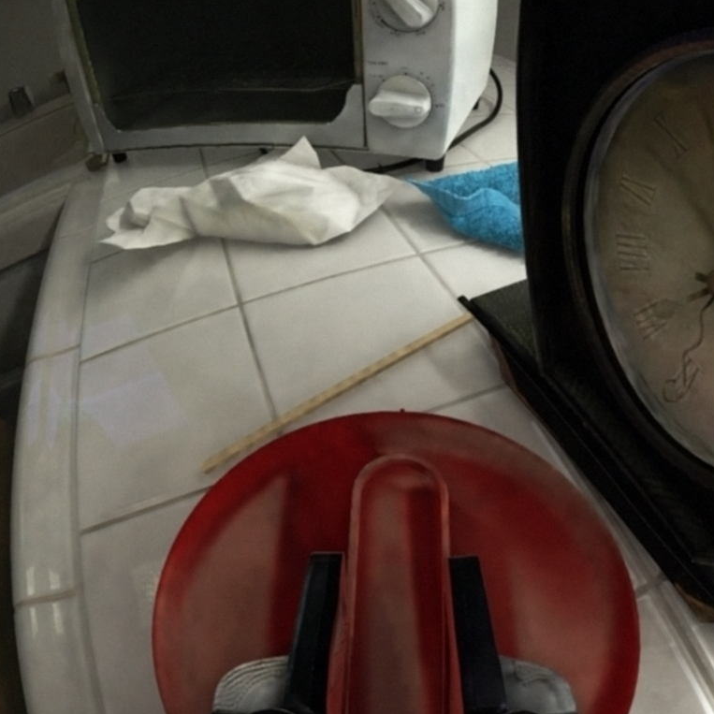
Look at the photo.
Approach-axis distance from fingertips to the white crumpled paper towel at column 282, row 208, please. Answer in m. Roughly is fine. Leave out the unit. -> 0.23
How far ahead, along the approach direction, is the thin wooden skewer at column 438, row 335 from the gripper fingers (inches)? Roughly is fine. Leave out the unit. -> 6
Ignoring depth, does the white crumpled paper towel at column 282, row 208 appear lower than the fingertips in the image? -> no
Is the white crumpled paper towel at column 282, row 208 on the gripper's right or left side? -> left
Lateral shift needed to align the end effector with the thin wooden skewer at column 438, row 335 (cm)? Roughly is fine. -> right 2
